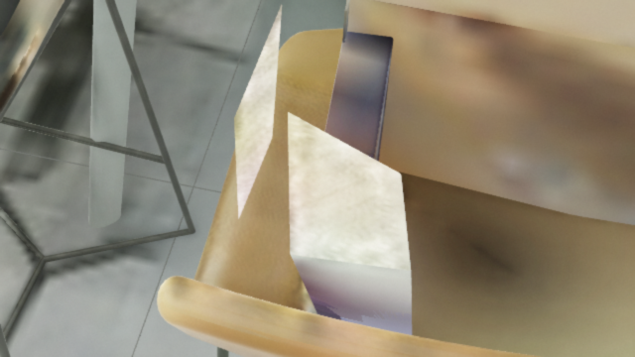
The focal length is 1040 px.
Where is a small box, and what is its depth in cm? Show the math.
Position in the image: (351, 187)
Edge pixels: (289, 224), (405, 222)
Size in pixels = √((405 - 289)² + (224 - 222)²) = 116 px
Real size ≈ 8.8 cm
Distance from the camera = focal length · real size / size in pixels = 1040 · 8.8 / 116 = 78.9 cm
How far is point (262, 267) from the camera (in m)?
1.04
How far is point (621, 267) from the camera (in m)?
1.04
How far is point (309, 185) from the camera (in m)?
0.81
